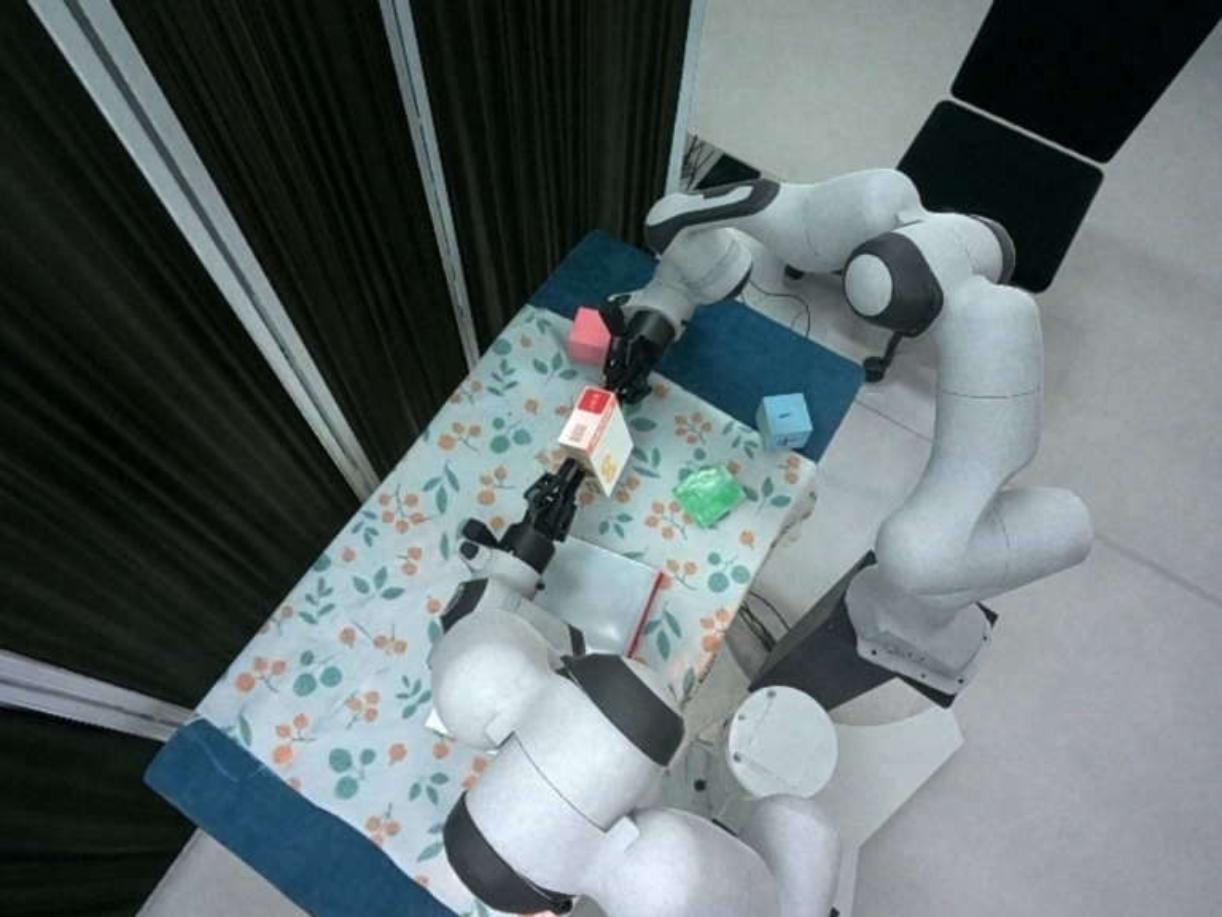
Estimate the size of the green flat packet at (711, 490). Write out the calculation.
Real size ≈ 9.5 cm
Edge pixels: (686, 510), (730, 476)
Apparent size = sqrt((730 - 686)^2 + (510 - 476)^2) = 56 px
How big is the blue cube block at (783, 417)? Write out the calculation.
Real size ≈ 9.2 cm
Edge pixels: (780, 394), (787, 448)
Apparent size = sqrt((787 - 780)^2 + (448 - 394)^2) = 54 px
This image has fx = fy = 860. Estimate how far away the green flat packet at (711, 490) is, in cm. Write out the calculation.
Distance from the camera = focal length * real size / apparent size = 860 * 9.5 / 56 = 145.9 cm
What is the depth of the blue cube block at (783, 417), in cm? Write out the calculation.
Distance from the camera = focal length * real size / apparent size = 860 * 9.2 / 54 = 146.5 cm
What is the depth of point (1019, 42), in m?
1.940
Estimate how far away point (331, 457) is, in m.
1.518
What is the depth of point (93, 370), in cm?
93.8
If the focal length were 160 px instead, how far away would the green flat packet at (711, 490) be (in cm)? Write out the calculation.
Distance from the camera = focal length * real size / apparent size = 160 * 9.5 / 56 = 27.1 cm
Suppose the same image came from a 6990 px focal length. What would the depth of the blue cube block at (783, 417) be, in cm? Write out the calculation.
Distance from the camera = focal length * real size / apparent size = 6990 * 9.2 / 54 = 1190.9 cm
